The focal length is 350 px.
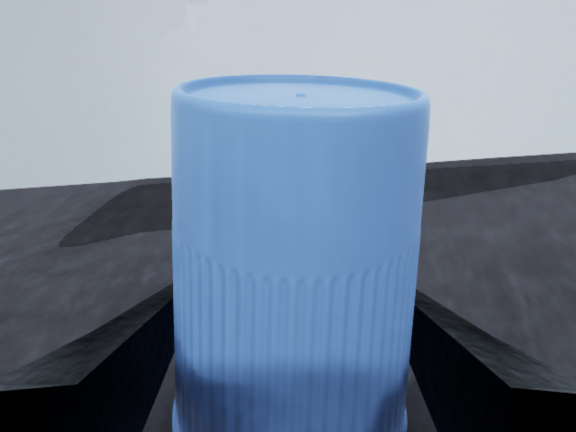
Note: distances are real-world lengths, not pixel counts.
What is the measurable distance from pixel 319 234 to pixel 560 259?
0.299 m

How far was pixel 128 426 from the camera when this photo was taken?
9.0 cm

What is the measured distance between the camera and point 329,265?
0.067 metres

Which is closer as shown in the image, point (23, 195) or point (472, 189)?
point (472, 189)

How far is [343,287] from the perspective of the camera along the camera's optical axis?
0.069 meters

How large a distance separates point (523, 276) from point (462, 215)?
0.289 ft

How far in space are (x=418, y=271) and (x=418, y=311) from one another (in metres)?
0.182

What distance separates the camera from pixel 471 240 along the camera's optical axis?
0.303 m

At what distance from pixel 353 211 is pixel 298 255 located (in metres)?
0.013

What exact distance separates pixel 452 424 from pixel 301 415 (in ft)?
0.140

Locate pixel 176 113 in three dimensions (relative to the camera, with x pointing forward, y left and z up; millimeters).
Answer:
(70, 22, 21)

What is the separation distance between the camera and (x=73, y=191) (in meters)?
0.453

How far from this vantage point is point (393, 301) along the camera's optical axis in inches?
3.07

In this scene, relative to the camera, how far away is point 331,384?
0.079 meters

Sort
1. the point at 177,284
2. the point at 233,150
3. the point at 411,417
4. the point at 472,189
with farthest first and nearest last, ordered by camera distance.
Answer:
the point at 472,189, the point at 411,417, the point at 177,284, the point at 233,150

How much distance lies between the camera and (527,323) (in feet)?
0.743

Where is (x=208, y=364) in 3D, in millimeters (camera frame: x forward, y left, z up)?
(84, 19, -36)

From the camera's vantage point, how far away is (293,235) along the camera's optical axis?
64mm

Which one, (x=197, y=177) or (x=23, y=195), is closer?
(x=197, y=177)

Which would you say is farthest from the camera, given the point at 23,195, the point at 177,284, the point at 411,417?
the point at 23,195

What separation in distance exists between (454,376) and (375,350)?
0.088 feet

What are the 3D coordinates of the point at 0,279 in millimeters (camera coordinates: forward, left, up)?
(313, 256, -57)

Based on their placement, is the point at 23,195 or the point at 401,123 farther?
the point at 23,195
